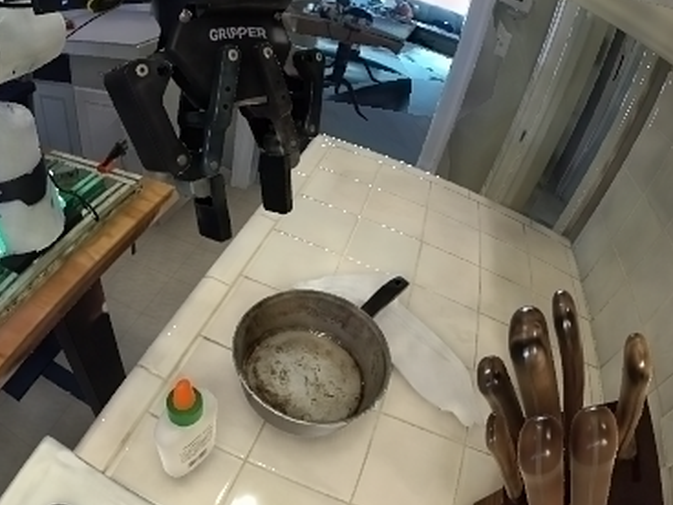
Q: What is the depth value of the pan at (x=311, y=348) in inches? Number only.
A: 18.5
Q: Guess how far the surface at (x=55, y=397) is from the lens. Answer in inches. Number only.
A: 44.2
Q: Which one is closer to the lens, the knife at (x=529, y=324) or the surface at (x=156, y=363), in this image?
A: knife at (x=529, y=324)
